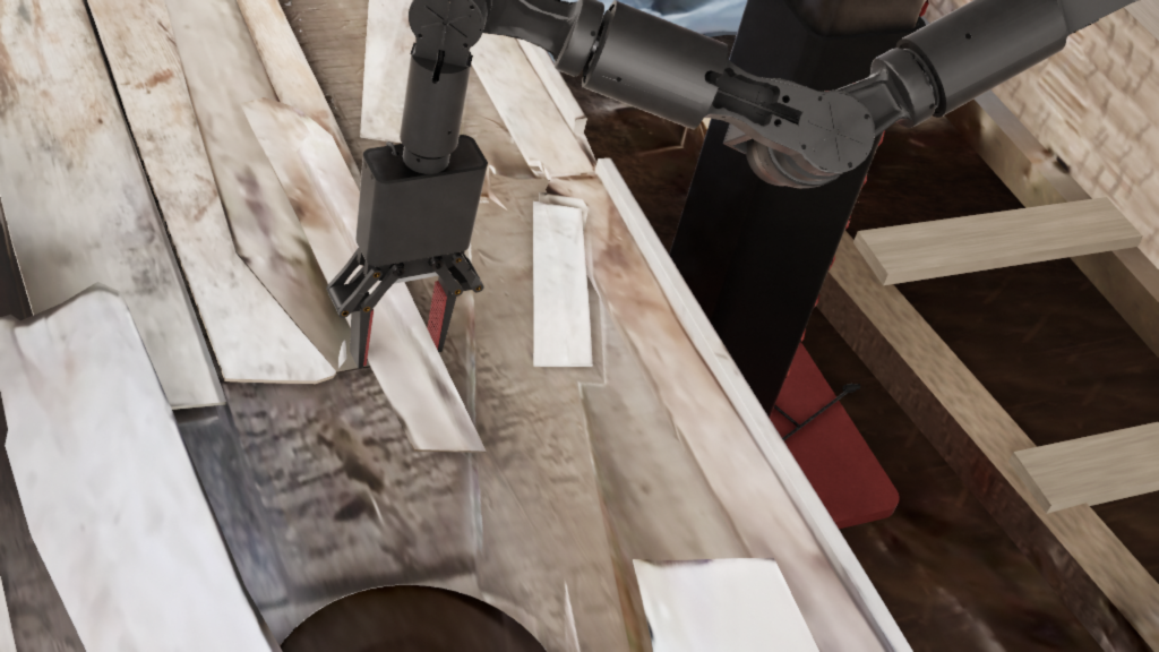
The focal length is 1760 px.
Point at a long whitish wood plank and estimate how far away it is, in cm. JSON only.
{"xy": [101, 388], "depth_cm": 143.3}
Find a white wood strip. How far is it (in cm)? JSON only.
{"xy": [565, 325], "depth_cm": 164.7}
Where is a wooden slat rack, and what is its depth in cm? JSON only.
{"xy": [909, 351], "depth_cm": 266.5}
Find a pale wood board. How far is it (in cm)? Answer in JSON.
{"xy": [242, 341], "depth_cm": 155.8}
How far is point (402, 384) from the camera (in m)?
1.529
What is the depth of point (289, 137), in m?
1.729
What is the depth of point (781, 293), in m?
2.295
